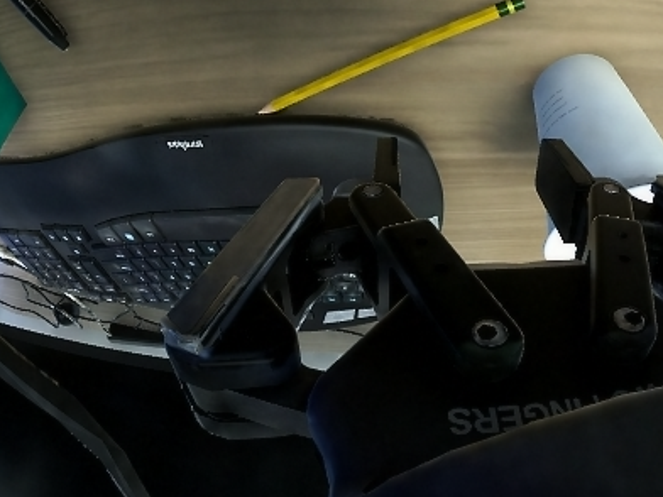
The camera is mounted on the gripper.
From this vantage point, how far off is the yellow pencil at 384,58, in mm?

236 mm

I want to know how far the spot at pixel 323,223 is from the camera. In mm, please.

117 mm

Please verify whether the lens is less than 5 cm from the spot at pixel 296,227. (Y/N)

N

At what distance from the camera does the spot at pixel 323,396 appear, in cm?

7.3 cm

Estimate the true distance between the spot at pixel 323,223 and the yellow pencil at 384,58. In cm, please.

15.6 cm

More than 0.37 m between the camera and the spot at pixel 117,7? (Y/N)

N

